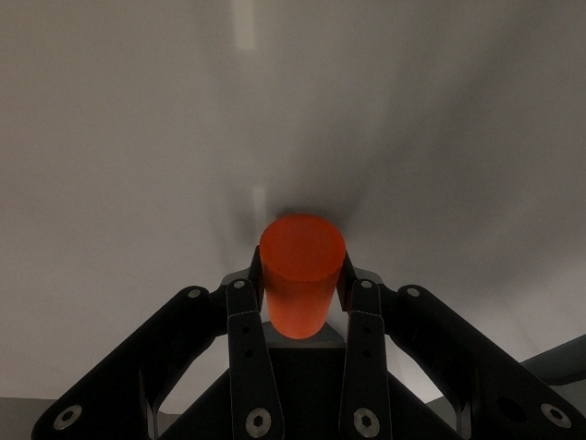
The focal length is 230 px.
* **the orange cylinder at (286, 256) depth:** 0.117 m.
* **the spot at (144, 87) distance from lens:** 0.103 m.
* **closer to viewer the spot at (42, 372) vs the spot at (415, 150):** The spot at (415, 150).
* **closer one (the spot at (238, 319), the spot at (72, 283)):** The spot at (238, 319).
* **the spot at (240, 425) camera distance:** 0.054 m.
* **the spot at (56, 169) distance to camera:** 0.134 m.
